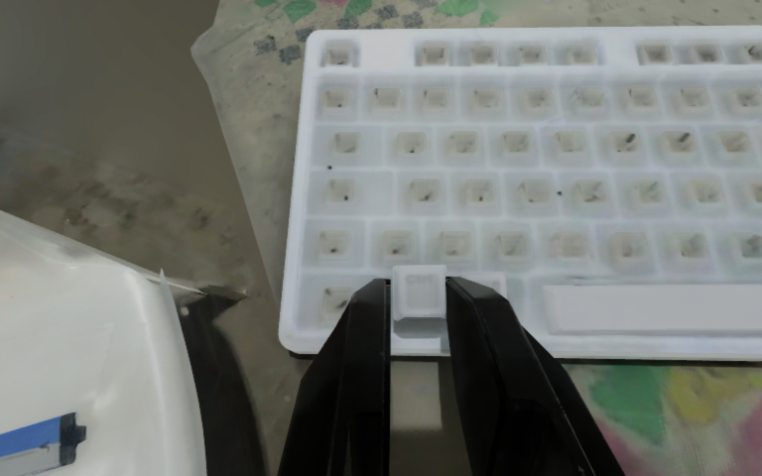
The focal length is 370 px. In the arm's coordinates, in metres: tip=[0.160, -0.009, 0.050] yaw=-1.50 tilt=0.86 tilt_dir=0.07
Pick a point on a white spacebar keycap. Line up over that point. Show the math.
White spacebar keycap: pixel (745, 304)
Going straight down, the gripper lands at: (416, 297)
Error right in the image ≈ 0.102 m
Error up in the image ≈ -0.002 m
Image right, in the arm's axes = (cos(yaw), sin(yaw)) = (cos(-1.50), sin(-1.50)) = (0.071, -0.997)
Image up, in the arm's axes = (-sin(yaw), cos(yaw)) = (0.997, 0.071)
Move = error right × image right + error up × image up = 0.102 × (0.071, -0.997) + (-0.002) × (0.997, 0.071) = (0.005, -0.102) m
Goal = tip + move = (0.160, -0.009) + (0.005, -0.102) = (0.165, -0.111) m
Length of the move = √(0.005² + (-0.102)²) = 0.102 m
Lined up already (within 0.02 m)? 0.102 ≥ 0.02, so no
